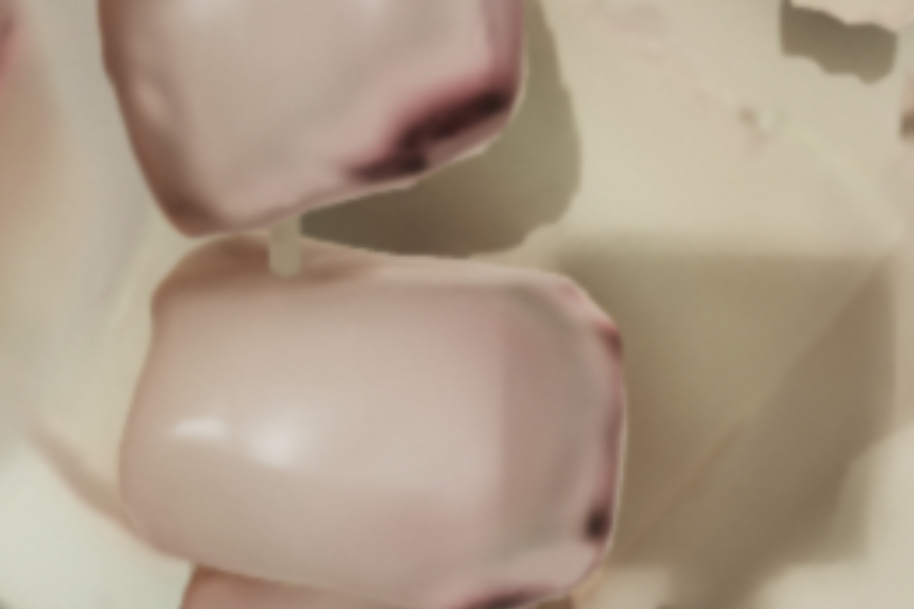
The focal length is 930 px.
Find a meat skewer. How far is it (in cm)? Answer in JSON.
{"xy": [393, 8], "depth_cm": 6.8}
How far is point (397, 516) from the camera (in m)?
0.09
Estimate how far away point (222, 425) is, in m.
0.09
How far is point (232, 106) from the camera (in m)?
0.07
